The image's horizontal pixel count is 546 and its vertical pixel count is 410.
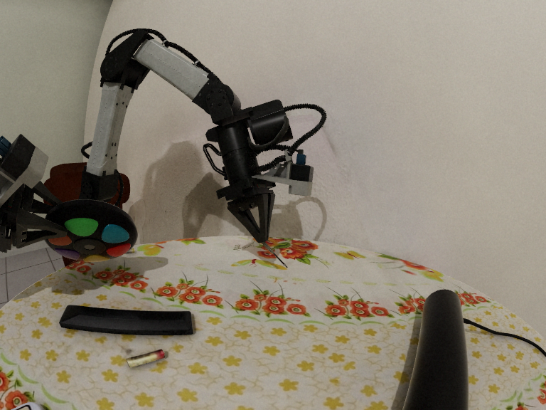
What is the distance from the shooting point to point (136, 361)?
169 millimetres

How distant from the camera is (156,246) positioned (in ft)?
1.51

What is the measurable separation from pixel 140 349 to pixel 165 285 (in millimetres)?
142

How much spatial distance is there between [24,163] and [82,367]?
0.21m

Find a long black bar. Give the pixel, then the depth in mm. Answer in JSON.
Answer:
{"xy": [72, 320], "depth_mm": 183}

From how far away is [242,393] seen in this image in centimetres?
16.8

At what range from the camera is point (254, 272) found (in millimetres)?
410

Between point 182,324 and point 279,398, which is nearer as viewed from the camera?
point 279,398

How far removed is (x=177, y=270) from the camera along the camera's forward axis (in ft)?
1.24

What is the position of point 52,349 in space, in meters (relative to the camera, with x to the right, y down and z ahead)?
(-0.243, 0.158, 0.141)

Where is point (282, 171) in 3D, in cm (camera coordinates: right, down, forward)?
(1.5, -5.3, 36.5)

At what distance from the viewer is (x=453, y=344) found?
0.500 ft

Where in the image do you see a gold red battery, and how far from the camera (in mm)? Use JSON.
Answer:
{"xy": [132, 360], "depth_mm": 168}

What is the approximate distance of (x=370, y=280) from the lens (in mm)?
407

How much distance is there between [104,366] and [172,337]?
0.295ft

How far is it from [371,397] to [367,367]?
0.04 m

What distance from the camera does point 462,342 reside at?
0.16 metres

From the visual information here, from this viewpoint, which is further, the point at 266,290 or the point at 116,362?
the point at 266,290

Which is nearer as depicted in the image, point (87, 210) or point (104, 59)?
point (87, 210)
